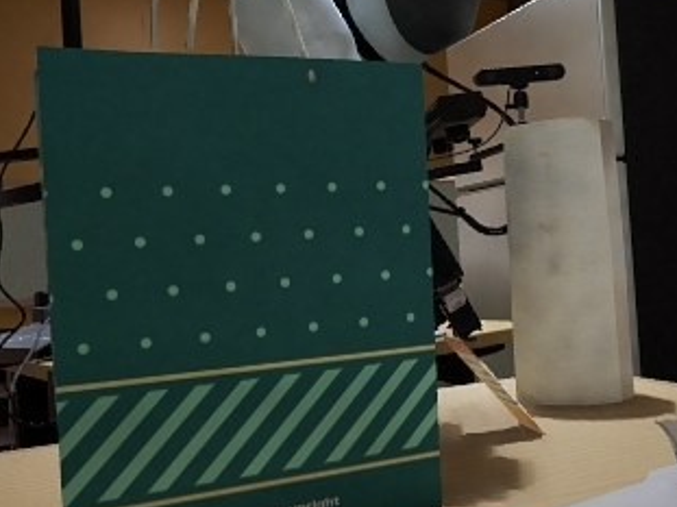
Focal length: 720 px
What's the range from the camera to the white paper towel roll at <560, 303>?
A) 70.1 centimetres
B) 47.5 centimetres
A
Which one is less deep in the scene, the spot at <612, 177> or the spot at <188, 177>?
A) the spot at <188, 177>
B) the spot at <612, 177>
A
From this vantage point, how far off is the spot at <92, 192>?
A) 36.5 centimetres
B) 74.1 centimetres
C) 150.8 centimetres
A
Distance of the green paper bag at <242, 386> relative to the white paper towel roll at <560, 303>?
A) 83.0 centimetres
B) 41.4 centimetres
B
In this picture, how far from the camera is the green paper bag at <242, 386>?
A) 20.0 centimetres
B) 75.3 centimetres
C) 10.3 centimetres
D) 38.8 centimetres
D
